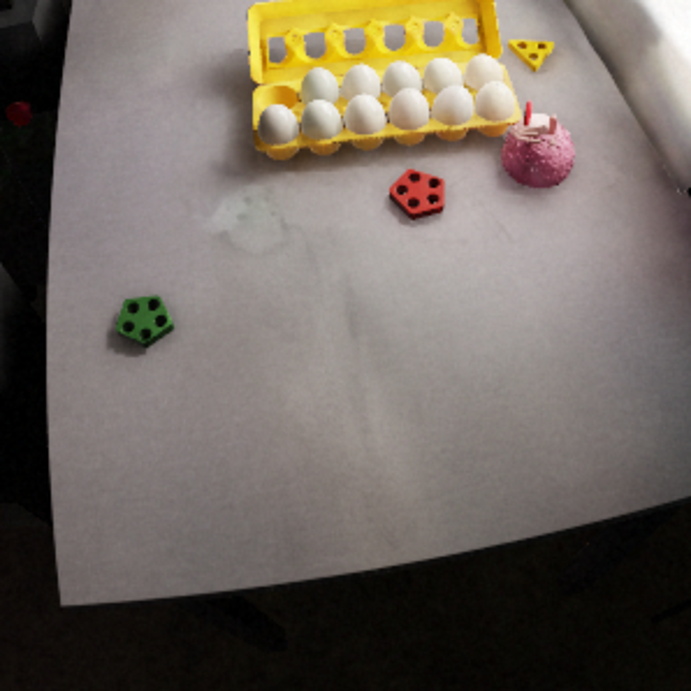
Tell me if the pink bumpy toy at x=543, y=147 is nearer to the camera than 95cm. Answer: Yes
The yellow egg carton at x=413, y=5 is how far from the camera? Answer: 79.9cm
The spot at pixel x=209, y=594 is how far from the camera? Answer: 56.6cm
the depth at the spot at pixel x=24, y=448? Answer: 85.6cm
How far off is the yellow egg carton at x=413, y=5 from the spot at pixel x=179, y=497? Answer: 57.4cm
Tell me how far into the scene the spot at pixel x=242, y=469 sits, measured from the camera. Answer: 60.7cm
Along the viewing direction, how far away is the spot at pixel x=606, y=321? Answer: 64.4cm
